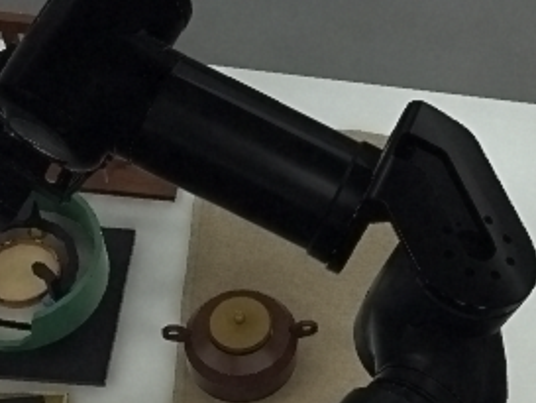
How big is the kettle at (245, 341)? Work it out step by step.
Real span ≈ 12.0 cm
Edges: (192, 379), (290, 310)
Apparent span = √((290 - 192)² + (379 - 310)²) = 120 px
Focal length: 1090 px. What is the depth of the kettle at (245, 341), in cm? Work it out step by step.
Depth = focal length · real span / apparent span = 1090 · 12.0 / 120 = 109.0 cm
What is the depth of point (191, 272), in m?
1.214
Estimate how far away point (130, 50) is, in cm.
63.7
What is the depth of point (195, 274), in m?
1.212
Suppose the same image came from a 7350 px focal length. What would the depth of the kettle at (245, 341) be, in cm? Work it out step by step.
Depth = focal length · real span / apparent span = 7350 · 12.0 / 120 = 735.0 cm
